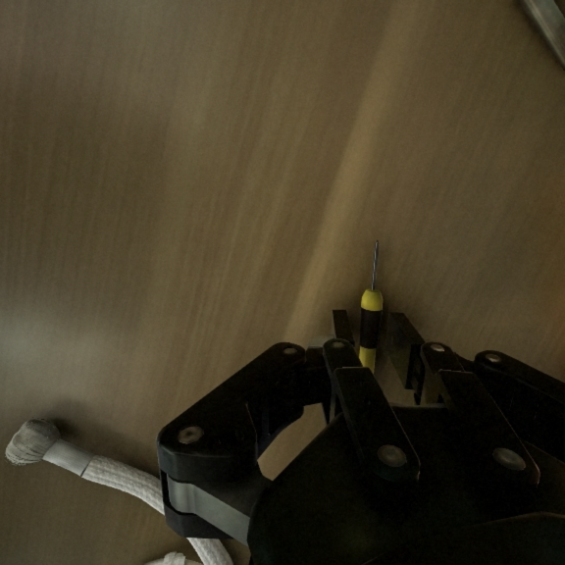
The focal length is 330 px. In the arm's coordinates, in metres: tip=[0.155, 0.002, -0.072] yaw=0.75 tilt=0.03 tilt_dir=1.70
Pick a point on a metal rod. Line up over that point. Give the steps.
Metal rod: pixel (555, 37)
Where the gripper would land: (364, 325)
Error right in the image ≈ 0.069 m
Error up in the image ≈ 0.135 m
Image right, in the arm's axes = (cos(yaw), sin(yaw)) = (cos(0.75), sin(0.75)) = (0.732, 0.682)
Image up, in the arm's axes = (-sin(yaw), cos(yaw)) = (-0.682, 0.732)
Move = error right * image right + error up * image up = 0.069 * (0.732, 0.682) + 0.135 * (-0.682, 0.732) = (-0.042, 0.146) m
Target = tip + move = (0.155, 0.002) + (-0.042, 0.146) = (0.113, 0.148) m
Length of the move = sqrt((-0.042)^2 + 0.146^2) = 0.152 m
Already lined up (within 0.02 m)? 0.152 >= 0.02, so no
